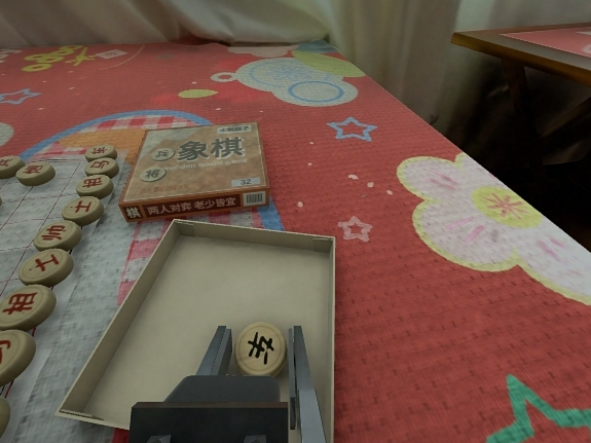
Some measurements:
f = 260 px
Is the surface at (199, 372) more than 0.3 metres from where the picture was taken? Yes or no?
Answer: no
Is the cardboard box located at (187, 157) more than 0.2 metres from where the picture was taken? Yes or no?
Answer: yes
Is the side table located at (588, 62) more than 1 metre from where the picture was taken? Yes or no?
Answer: no
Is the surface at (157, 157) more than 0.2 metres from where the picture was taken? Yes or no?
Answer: yes
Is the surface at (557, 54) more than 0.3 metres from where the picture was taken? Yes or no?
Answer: yes
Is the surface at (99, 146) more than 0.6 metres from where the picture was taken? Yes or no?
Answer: no
